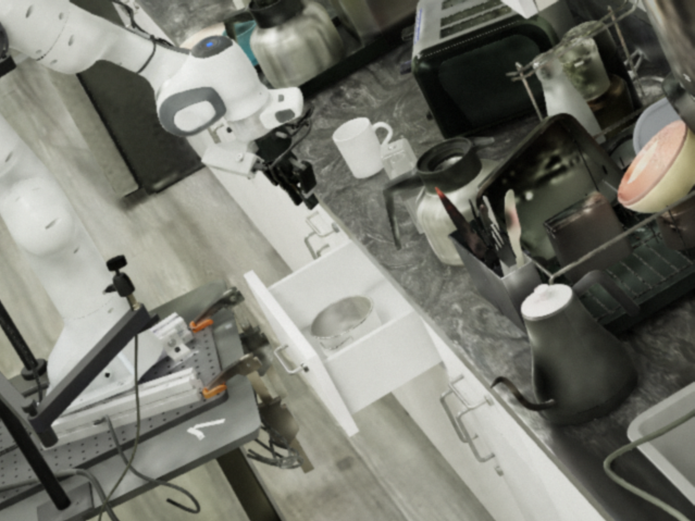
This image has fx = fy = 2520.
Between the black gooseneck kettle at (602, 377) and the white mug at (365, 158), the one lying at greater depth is the white mug.
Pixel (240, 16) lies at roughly 4.86 meters from the camera.
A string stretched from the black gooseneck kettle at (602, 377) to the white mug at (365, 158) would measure 1.05 meters.
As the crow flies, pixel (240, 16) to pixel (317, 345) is 0.79 meters.
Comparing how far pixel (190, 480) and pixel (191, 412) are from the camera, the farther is pixel (190, 480).
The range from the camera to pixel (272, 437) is 4.33 meters.
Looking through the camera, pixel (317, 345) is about 4.39 meters away.
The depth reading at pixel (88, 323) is 4.25 meters.
